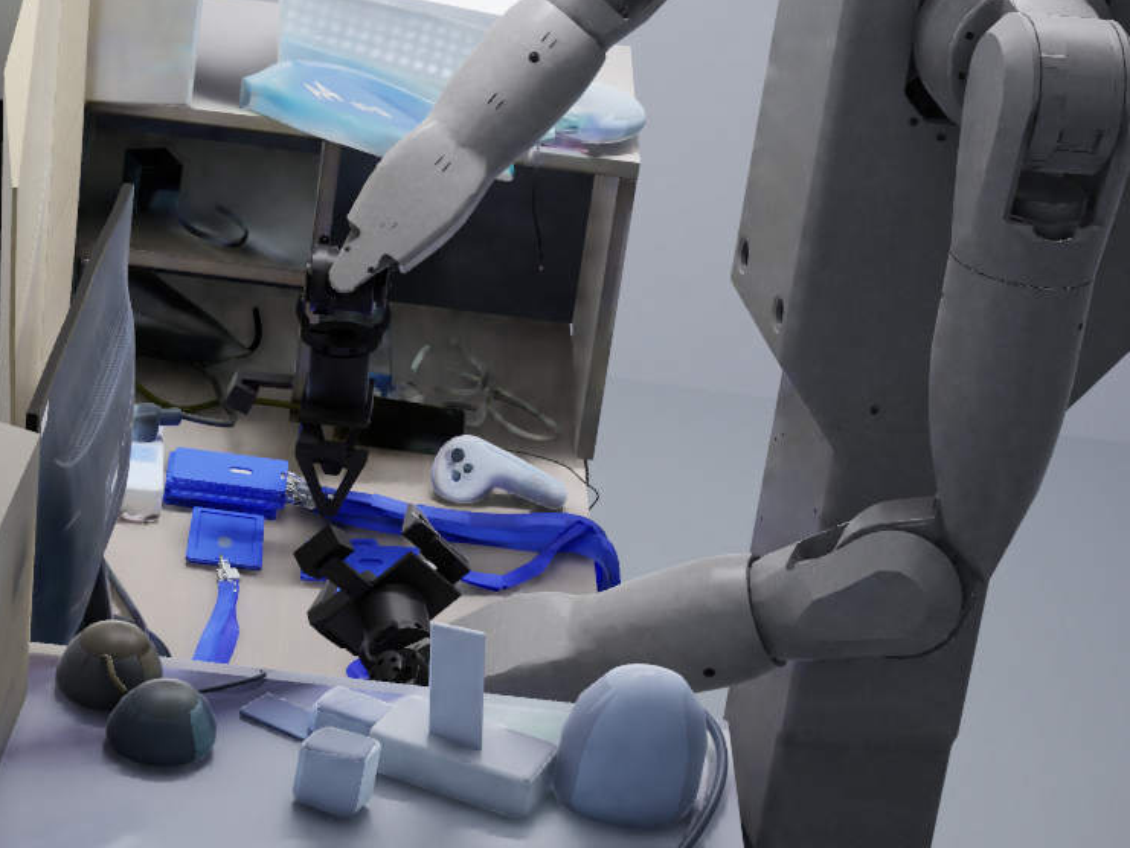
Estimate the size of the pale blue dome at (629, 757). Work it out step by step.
Real span ~ 11.5 cm
Endpoints: (616, 826), (648, 665)
Apparent span = sqrt((648 - 616)**2 + (826 - 665)**2) = 164 px
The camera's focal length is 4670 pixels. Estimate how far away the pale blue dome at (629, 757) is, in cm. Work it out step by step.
Distance from the camera = focal length * real span / apparent span = 4670 * 11.5 / 164 = 327.5 cm
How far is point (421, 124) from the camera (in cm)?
432.2
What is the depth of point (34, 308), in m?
4.123
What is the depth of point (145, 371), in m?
4.751
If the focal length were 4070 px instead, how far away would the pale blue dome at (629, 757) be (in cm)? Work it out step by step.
Distance from the camera = focal length * real span / apparent span = 4070 * 11.5 / 164 = 285.4 cm
